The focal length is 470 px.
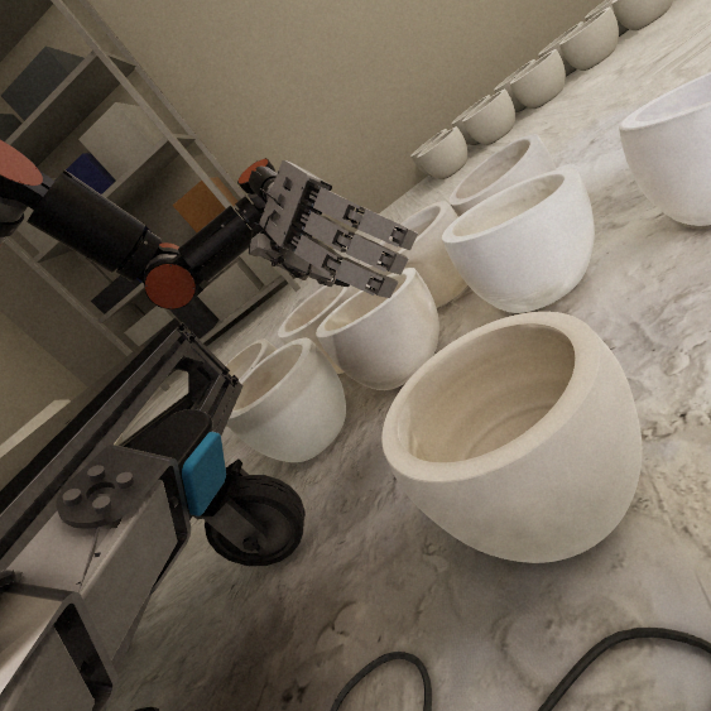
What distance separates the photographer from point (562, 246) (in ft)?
2.196

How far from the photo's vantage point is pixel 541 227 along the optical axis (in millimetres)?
654

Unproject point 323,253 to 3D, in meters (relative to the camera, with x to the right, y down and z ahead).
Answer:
(-0.039, -0.129, 0.589)

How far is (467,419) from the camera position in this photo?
536 millimetres

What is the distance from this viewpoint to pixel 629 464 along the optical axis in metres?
0.360

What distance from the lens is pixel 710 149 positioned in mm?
557

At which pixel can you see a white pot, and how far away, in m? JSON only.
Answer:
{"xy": [509, 262], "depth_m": 0.684}

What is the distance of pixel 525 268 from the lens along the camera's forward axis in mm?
684

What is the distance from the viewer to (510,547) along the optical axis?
376 mm

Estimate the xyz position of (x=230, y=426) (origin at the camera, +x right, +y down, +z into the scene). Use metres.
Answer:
(-0.225, 0.128, 0.845)

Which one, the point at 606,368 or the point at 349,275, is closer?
the point at 606,368

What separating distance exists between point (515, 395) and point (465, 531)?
0.198 m

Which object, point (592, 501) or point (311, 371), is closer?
point (592, 501)

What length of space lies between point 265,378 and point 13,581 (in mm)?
903

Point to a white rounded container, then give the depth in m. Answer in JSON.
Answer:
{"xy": [538, 413], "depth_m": 0.517}

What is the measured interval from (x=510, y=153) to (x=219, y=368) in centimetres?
83.0

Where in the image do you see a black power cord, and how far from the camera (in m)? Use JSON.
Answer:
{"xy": [555, 696], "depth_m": 0.342}

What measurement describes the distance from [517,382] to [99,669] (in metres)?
0.480

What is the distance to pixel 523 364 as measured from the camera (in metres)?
0.506

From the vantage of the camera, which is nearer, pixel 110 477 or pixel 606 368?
pixel 110 477
